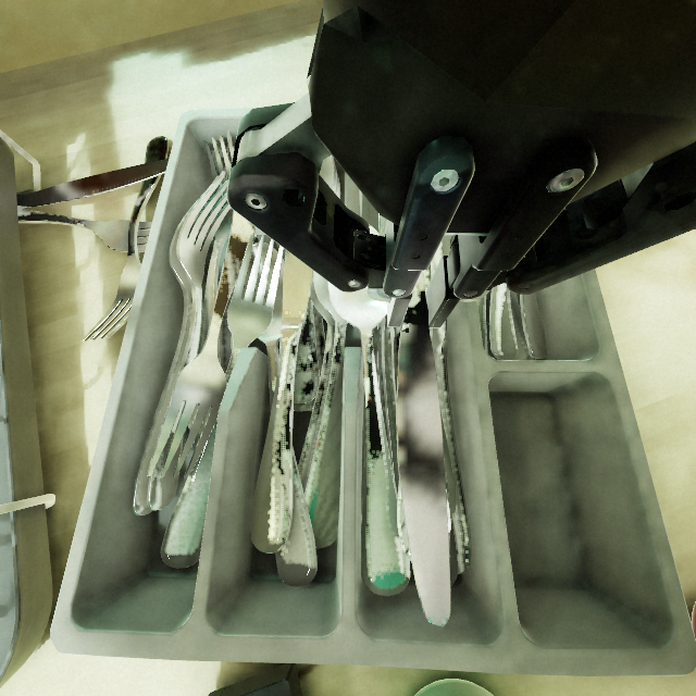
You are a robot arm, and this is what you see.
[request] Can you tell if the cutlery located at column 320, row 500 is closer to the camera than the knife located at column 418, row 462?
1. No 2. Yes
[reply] 1
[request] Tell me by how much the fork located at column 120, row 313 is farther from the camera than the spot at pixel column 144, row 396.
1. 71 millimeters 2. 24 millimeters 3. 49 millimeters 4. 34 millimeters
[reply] 4
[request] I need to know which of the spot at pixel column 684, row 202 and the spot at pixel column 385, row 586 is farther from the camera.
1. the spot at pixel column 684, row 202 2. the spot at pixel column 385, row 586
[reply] 2
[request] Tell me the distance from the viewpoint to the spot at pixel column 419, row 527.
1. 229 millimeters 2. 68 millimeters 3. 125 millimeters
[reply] 3
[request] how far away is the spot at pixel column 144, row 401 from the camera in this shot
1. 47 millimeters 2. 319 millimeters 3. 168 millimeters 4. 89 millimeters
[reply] 3
